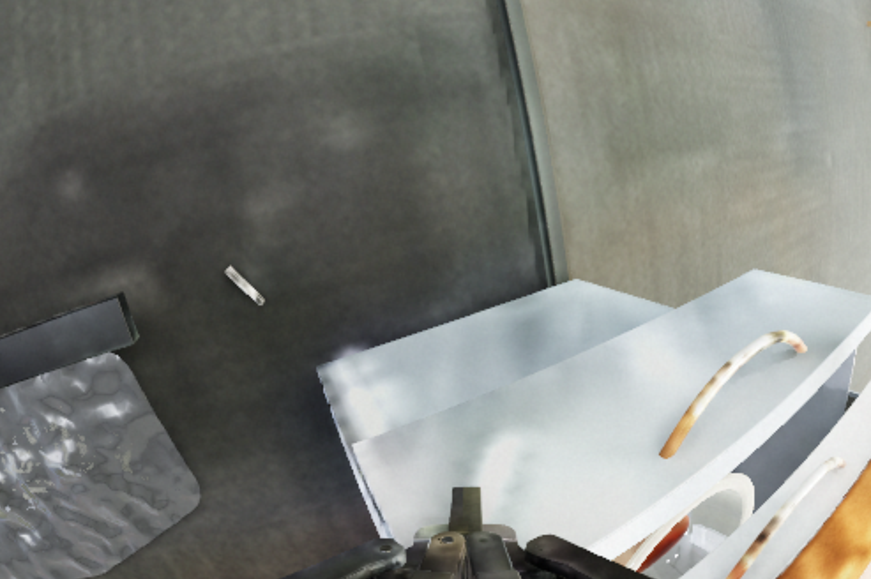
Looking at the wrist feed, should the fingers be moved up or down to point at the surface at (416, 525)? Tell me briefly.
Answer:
Down, as the camera sees it.
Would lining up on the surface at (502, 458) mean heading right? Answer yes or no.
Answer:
Yes
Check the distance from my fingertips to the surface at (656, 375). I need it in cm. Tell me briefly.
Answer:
Something like 15.0 cm.
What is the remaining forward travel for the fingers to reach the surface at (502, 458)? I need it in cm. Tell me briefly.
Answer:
Roughly 4.5 cm.
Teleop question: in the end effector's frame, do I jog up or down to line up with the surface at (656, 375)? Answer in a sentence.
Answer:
It's up.
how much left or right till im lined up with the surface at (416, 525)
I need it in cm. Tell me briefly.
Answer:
2.2 cm to the left, approximately.
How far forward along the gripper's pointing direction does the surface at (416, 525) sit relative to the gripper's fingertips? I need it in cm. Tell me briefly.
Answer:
0.8 cm.
